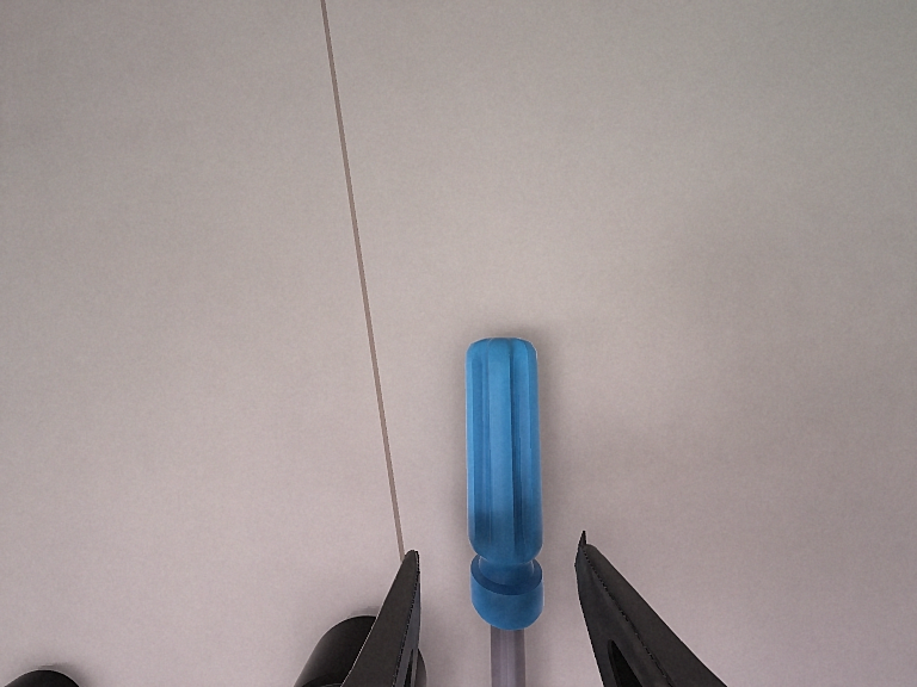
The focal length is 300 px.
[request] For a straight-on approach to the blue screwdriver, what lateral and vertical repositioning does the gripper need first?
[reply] Right by 0.0 centimeters, up by 2.3 centimeters
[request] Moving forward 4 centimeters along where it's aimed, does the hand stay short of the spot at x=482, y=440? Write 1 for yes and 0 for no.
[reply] 0
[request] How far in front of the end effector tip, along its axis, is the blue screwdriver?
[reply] Roughly 1.0 centimeters
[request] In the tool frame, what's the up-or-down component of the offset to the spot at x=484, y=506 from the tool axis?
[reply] Up by 1.1 centimeters
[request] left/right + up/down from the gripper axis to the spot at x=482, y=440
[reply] Left by 0.4 centimeters, up by 2.9 centimeters
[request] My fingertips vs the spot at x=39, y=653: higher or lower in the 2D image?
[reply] Higher
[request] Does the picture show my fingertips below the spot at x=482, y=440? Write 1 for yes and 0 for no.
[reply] 1
